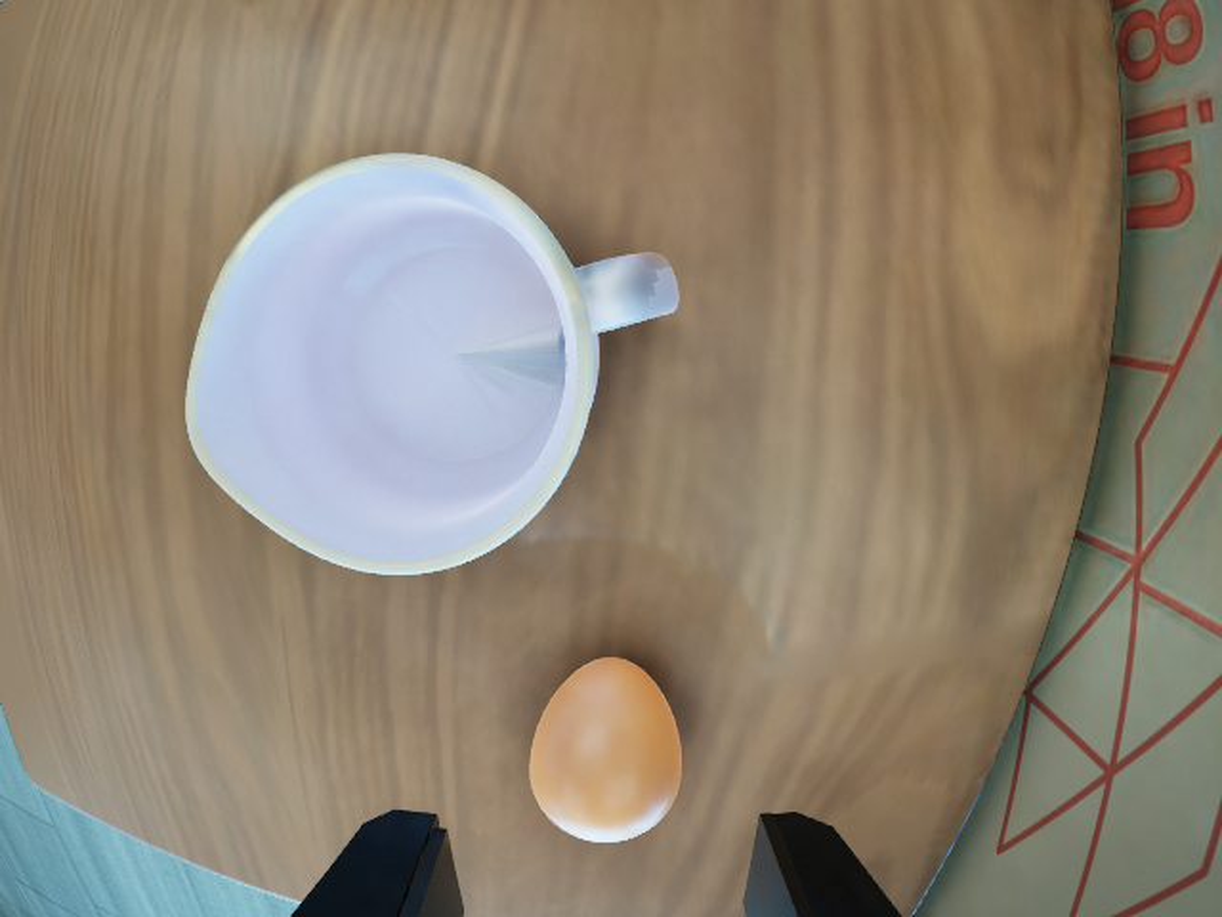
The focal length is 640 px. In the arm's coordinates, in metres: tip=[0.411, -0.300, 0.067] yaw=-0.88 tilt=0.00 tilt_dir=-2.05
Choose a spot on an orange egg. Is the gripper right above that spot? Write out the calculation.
Orange egg: pixel (579, 765)
Where the gripper would land: (606, 818)
Error right in the picture ≈ -0.005 m
Error up in the picture ≈ 0.010 m
Picture right, in the arm's axes = (cos(yaw), sin(yaw)) = (cos(-0.88), sin(-0.88)) = (0.637, -0.771)
Picture up, in the arm's axes = (-sin(yaw), cos(yaw)) = (0.771, 0.637)
Move = error right × picture right + error up × picture up = -0.005 × (0.637, -0.771) + 0.010 × (0.771, 0.637) = (0.005, 0.010) m
Target = tip + move = (0.411, -0.300) + (0.005, 0.010) = (0.416, -0.290) m
Distance to move = √(0.005² + 0.010²) = 0.011 m
Lined up (within 0.02 m)? 0.011 < 0.02, so yes
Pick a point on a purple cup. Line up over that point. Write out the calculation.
Purple cup: pixel (369, 297)
Where the gripper would land: (606, 818)
Error right in the picture ≈ -0.046 m
Error up in the picture ≈ 0.095 m
Picture right, in the arm's axes = (cos(yaw), sin(yaw)) = (cos(-0.88), sin(-0.88)) = (0.637, -0.771)
Picture up, in the arm's axes = (-sin(yaw), cos(yaw)) = (0.771, 0.637)
Move = error right × picture right + error up × picture up = -0.046 × (0.637, -0.771) + 0.095 × (0.771, 0.637) = (0.044, 0.096) m
Target = tip + move = (0.411, -0.300) + (0.044, 0.096) = (0.455, -0.204) m
Distance to move = √(0.044² + 0.096²) = 0.106 m
Lined up before moving (within 0.02 m)? 0.106 ≥ 0.02, so no
